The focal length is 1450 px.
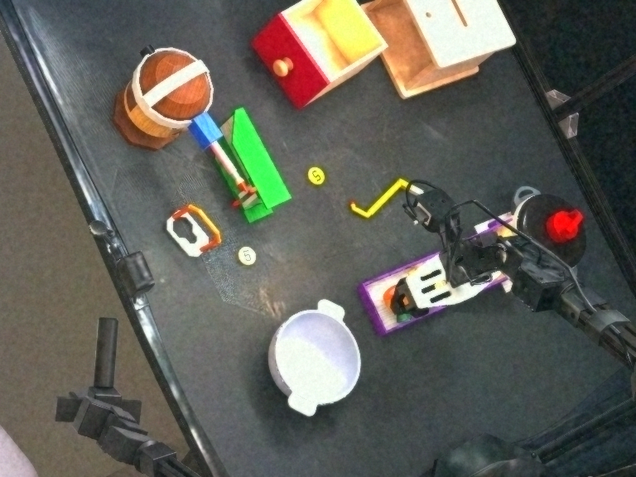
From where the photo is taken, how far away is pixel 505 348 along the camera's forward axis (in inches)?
79.52

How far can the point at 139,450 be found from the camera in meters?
1.51

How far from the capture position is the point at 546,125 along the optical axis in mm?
2184

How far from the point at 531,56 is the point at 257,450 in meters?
0.77

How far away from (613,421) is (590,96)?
18.33 inches

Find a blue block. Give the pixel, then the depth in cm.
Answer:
(211, 131), 178.3 cm

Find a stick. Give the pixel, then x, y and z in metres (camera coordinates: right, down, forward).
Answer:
(373,209), at (0.075, -0.039, 1.981)

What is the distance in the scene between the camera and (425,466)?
6.236 feet

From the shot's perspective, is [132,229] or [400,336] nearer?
[132,229]

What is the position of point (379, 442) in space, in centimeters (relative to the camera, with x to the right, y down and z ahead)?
(8.0, 26.4, 188.1)

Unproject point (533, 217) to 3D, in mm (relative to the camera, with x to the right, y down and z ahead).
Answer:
(300, -29, 2021)

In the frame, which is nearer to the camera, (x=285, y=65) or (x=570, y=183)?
(x=285, y=65)

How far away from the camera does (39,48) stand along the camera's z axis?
1834mm

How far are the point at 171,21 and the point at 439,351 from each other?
57.1 cm

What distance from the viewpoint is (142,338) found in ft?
5.87

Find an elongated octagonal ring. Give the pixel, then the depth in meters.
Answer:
[185, 244], 1.836 meters

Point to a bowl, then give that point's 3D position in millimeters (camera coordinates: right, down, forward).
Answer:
(312, 361), at (-7, 158, 1868)

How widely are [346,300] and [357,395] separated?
0.13m

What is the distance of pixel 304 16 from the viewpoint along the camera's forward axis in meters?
2.04

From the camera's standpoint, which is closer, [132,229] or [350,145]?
[132,229]

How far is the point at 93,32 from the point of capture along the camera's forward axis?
1.88m
